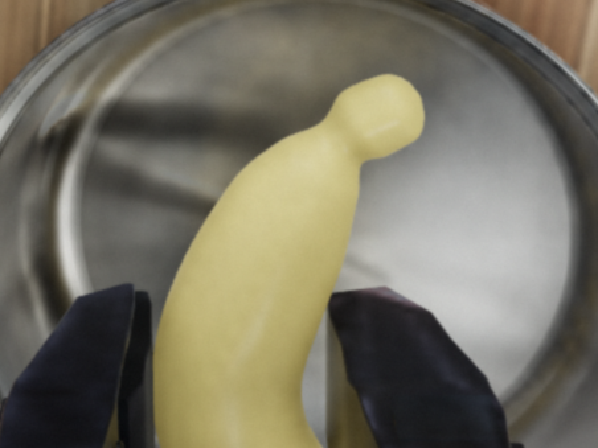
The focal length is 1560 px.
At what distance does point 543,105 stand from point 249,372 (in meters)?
0.062

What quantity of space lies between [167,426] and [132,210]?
44 mm

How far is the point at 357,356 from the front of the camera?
0.199 metres

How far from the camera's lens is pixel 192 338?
0.206m

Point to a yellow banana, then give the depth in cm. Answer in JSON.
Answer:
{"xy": [241, 308], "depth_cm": 20.3}

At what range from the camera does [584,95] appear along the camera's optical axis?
0.660ft

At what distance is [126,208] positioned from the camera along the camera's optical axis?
0.245 meters

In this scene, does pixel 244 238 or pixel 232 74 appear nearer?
pixel 244 238

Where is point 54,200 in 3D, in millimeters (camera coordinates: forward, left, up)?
(245, 39, 4)

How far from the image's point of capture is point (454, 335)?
0.247 m

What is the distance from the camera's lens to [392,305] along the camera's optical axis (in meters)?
0.213

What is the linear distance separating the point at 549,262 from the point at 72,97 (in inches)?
3.05

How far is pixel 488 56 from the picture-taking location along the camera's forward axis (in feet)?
0.752

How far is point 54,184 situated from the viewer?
0.243m

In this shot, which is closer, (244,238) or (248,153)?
(244,238)

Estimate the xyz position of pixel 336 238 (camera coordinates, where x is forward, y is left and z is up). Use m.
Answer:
(0.205, -0.005, -0.002)

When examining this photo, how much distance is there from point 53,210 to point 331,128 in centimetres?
6.1

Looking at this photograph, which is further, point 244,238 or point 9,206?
point 9,206
